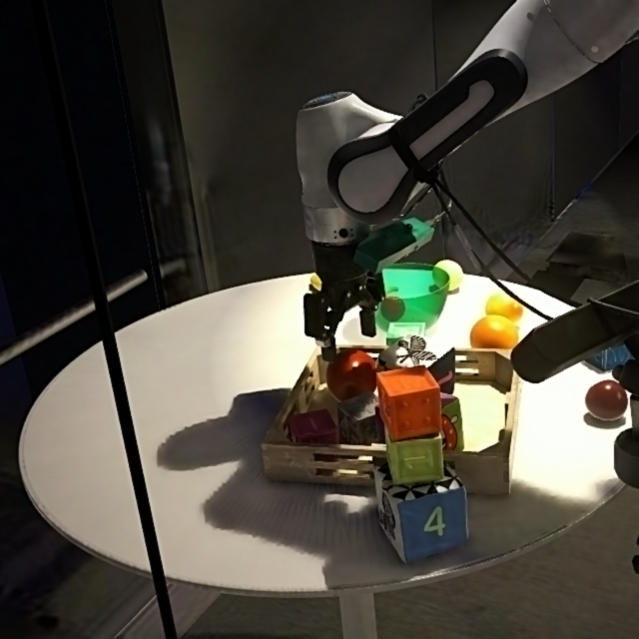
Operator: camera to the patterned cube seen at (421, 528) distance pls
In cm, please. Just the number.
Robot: 99.3
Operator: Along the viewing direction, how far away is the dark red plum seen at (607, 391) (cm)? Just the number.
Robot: 121.4
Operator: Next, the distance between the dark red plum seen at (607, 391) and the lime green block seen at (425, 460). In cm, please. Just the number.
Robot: 34.5
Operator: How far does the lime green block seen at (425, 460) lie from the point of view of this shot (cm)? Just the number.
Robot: 99.3
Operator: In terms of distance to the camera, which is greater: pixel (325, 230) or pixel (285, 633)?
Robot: pixel (285, 633)
